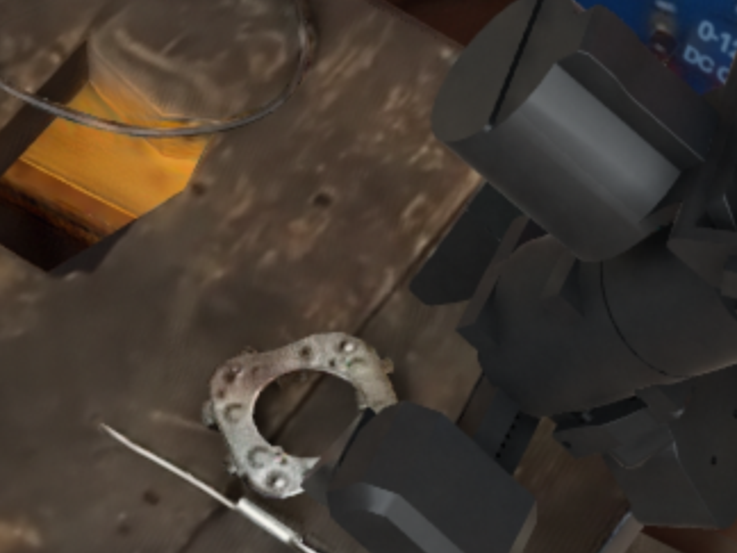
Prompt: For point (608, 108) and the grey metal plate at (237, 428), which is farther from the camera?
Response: The grey metal plate at (237, 428)

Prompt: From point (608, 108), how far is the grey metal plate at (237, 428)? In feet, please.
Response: 0.9 feet

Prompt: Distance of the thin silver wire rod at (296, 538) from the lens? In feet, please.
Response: 4.4 feet

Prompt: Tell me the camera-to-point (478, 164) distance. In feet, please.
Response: 3.7 feet

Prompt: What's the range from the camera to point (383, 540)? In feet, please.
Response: 4.0 feet

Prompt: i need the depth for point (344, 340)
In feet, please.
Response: 4.5 feet

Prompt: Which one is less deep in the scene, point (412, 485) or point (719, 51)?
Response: Point (412, 485)

